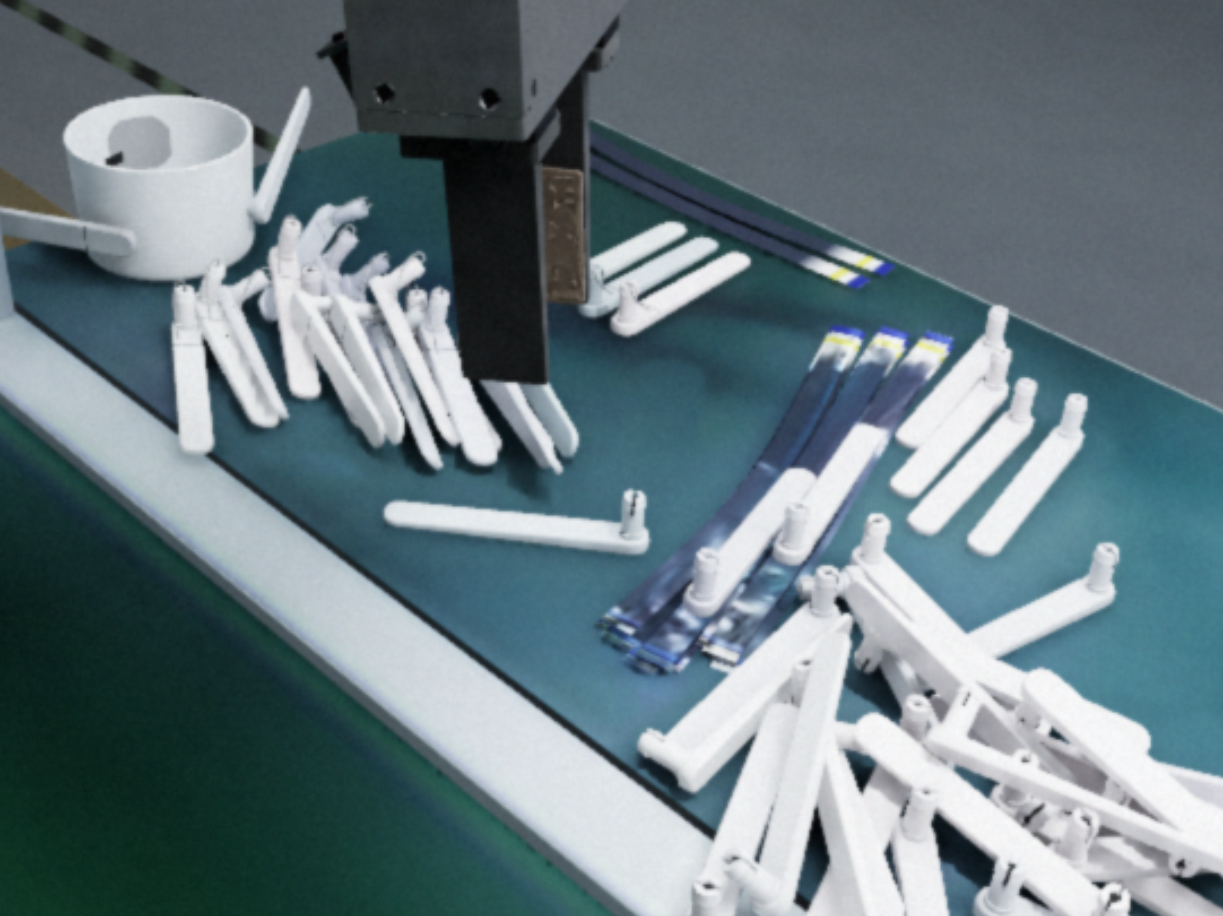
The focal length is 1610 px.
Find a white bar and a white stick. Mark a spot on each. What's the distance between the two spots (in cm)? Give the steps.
White bar: at (552, 530), depth ≈ 62.9 cm
White stick: at (358, 353), depth ≈ 69.7 cm
Difference across the image ≈ 11.3 cm
Depth difference = 69.7 - 62.9 = 6.8 cm
Distance = sqrt(difference across the image^2 + depth difference^2) = sqrt(11.3^2 + 6.8^2) = 13.2 cm
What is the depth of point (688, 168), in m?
0.916
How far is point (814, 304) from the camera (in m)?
0.798
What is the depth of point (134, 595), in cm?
60.4
